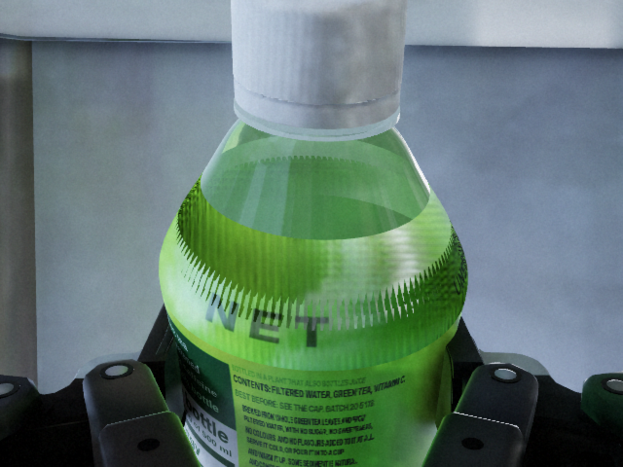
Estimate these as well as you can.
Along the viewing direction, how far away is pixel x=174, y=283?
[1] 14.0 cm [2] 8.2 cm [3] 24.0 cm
1
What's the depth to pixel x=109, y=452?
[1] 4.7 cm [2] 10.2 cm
2
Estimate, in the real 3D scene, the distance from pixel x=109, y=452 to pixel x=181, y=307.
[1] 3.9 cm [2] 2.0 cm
1
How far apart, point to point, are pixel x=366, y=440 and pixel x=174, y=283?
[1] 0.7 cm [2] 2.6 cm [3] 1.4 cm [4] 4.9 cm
4
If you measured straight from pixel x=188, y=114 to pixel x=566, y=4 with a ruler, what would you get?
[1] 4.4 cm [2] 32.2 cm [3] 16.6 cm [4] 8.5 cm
3
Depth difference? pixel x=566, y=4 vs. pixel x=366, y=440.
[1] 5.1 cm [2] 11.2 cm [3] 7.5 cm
2
